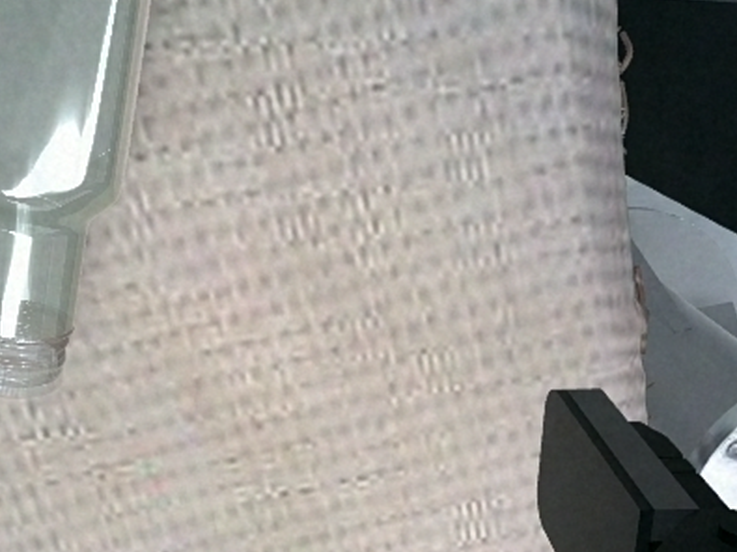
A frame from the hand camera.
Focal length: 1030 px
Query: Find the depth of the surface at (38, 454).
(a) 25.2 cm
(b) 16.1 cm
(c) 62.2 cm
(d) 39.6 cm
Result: d
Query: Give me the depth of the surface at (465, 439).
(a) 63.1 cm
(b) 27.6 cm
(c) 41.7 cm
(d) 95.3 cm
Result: c
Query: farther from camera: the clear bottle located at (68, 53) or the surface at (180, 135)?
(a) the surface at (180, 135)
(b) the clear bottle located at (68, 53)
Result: a
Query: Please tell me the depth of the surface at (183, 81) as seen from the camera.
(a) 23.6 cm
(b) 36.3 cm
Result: b
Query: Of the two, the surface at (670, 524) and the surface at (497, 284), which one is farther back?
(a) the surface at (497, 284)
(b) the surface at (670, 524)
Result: a
